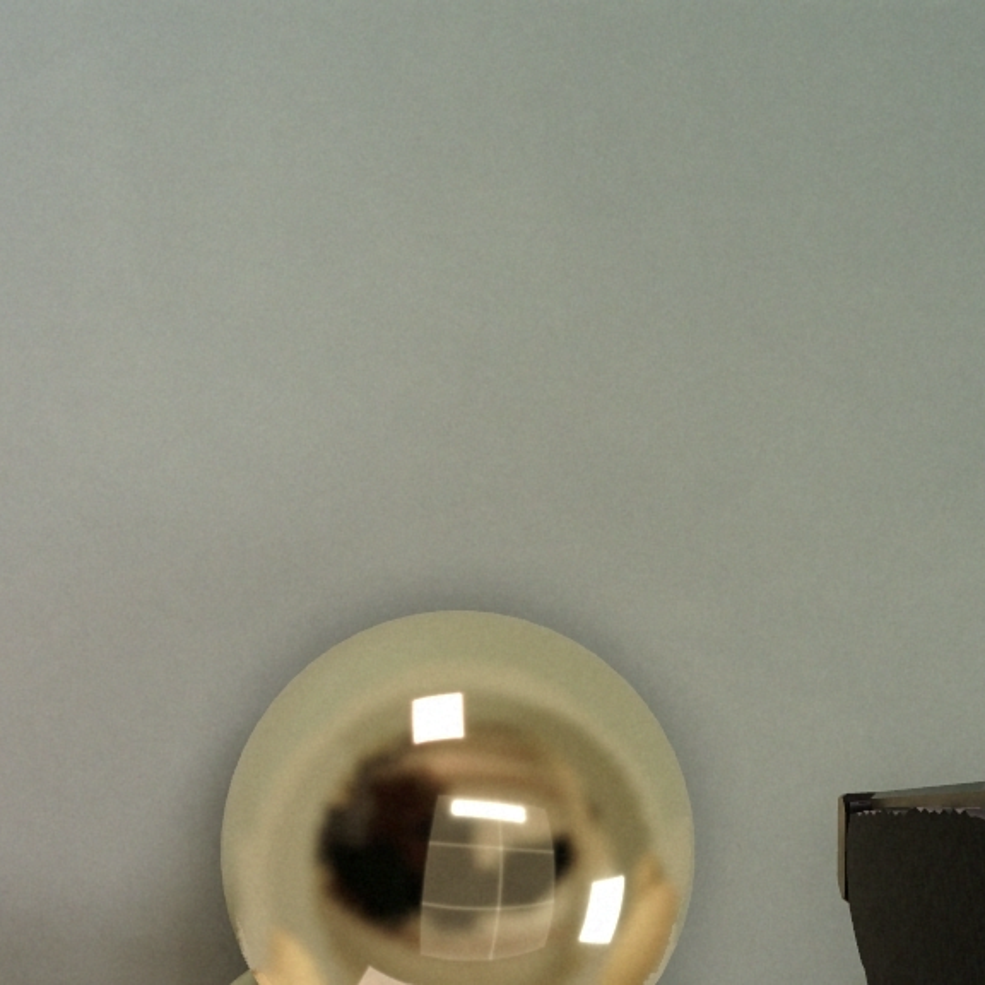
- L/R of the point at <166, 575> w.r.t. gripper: Left.
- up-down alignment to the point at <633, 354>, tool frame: Up 2.1 centimetres.
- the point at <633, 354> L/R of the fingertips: Right.
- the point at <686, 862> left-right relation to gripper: Right.
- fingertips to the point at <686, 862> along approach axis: 1.7 centimetres.
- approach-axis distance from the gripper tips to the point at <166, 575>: 3.9 centimetres.
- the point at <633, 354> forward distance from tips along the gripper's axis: 4.2 centimetres.
